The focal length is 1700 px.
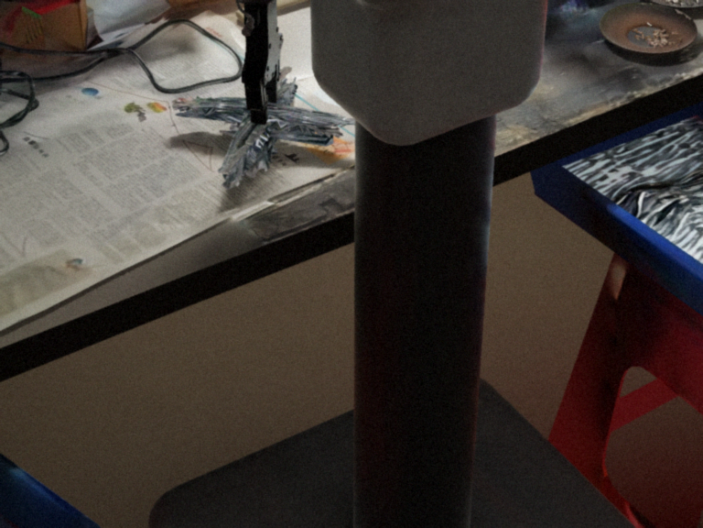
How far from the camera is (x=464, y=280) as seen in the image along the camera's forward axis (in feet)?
5.293

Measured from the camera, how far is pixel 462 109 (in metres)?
1.469

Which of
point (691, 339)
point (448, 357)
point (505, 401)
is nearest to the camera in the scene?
point (448, 357)

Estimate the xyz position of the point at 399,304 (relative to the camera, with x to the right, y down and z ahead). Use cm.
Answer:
(4.6, 3.9, 162.0)

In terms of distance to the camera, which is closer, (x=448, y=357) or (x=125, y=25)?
(x=448, y=357)

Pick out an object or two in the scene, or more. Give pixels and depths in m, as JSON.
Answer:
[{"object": "shiny strips", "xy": [625, 164], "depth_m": 2.061}, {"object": "black power cord", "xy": [17, 118], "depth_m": 1.912}, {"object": "brown dish", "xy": [622, 22], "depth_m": 2.089}]

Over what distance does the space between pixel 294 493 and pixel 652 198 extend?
0.542 meters

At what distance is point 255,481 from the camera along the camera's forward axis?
78.42 inches

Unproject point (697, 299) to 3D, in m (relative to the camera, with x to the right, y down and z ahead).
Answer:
(0.386, 0.039, 1.899)

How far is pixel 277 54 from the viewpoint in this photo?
1.857 m

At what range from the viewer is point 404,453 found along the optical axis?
68.51 inches

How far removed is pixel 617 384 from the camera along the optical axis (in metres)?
2.100

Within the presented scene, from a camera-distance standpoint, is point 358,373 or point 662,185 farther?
point 662,185

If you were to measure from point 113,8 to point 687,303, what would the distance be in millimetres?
772

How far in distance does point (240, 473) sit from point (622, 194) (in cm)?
55.6

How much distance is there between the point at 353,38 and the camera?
1432mm

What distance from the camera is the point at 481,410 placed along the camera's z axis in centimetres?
208.7

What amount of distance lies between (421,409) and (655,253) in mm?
386
